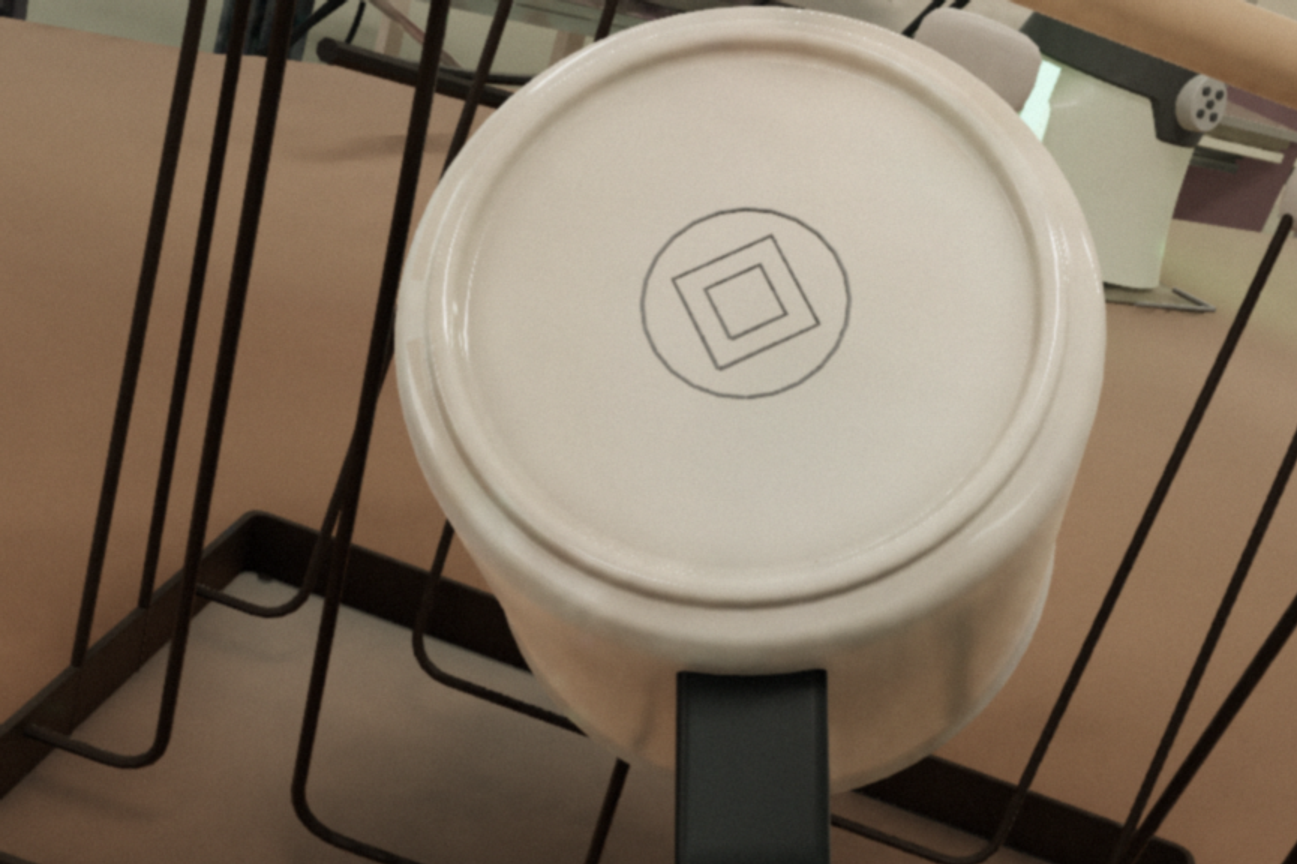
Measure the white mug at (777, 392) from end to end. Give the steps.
Actual span ≈ 10.8 cm
Edges: (602, 39), (949, 739)
Apparent span = sqrt((949 - 602)^2 + (739 - 39)^2) = 781 px
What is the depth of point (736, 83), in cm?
18.9
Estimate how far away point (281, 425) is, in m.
0.426
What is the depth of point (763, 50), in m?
0.190
